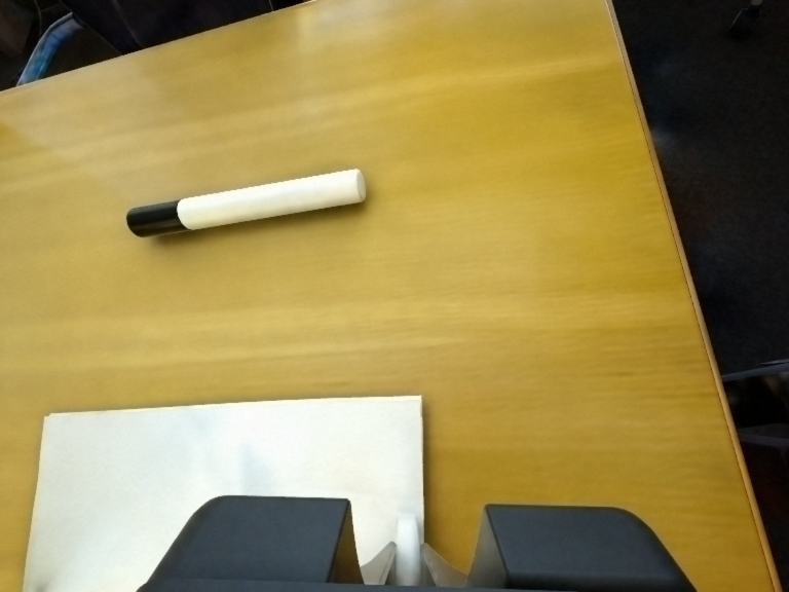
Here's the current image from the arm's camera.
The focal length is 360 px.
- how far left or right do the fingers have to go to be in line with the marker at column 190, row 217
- Left 123 millimetres
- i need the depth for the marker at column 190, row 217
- 204 millimetres
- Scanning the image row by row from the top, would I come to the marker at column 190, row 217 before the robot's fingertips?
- Yes
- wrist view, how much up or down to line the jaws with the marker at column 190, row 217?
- Up 119 millimetres
